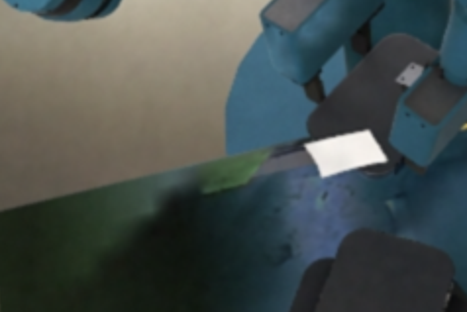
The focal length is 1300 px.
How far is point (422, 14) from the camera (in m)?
1.656
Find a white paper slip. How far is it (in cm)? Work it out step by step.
Location: (334, 157)
Endpoints: (314, 160), (378, 144)
Size in the image = √((378 - 314)² + (160 - 144)²) = 66 px
True size ≈ 6.7 cm
Distance = focal length × true size / size in the image = 1300 × 6.7 / 66 = 132.0 cm
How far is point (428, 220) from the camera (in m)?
1.360
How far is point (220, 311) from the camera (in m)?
1.349
